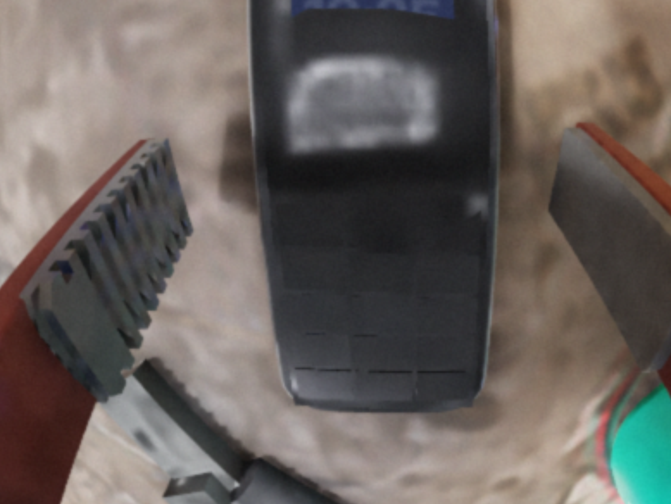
From the lens, the small black mobile phone seen at (371, 221) is about 0.080 metres away.
The distance between the lens and point (433, 209) is 0.079 metres.
In the real scene, point (509, 75) and the small black mobile phone seen at (371, 221) are separated by 0.044 metres, point to point.
The estimated depth of point (537, 327) from the camera is 0.098 metres.
In the real scene, point (537, 327) and point (114, 28) are separated by 0.127 metres, point to point.
Relative to the camera, point (509, 75) sits at a depth of 0.081 metres.
